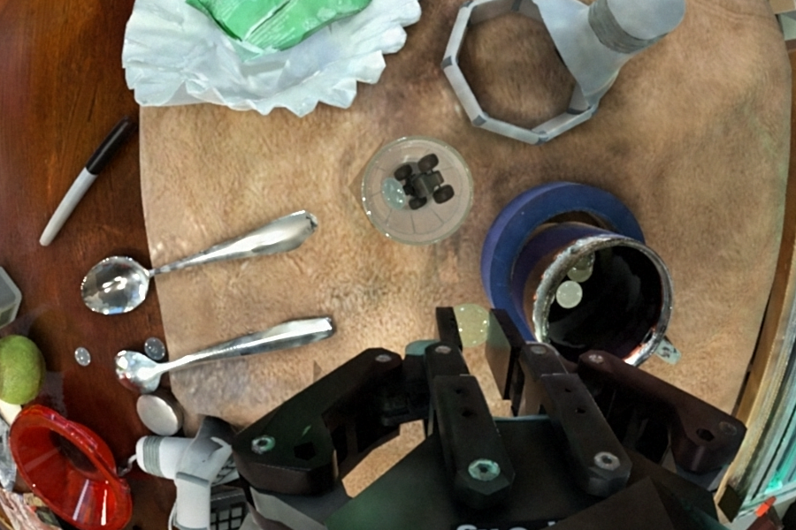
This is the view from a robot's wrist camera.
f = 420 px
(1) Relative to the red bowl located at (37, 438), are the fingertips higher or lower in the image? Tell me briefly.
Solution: The fingertips are higher in the image.
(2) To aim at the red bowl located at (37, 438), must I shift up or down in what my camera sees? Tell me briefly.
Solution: Down, in the camera frame.
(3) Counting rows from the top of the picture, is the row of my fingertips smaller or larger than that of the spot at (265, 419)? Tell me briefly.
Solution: The row number is smaller for the fingertips.
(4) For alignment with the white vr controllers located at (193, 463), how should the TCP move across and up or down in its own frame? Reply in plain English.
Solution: Needs 0.173 m to the left and 0.116 m down to point at the white vr controllers located at (193, 463).
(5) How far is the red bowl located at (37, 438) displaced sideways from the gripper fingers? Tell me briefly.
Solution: Should be 0.394 m to the left.
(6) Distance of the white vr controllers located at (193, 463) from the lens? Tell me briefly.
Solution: About 0.247 m from the camera.
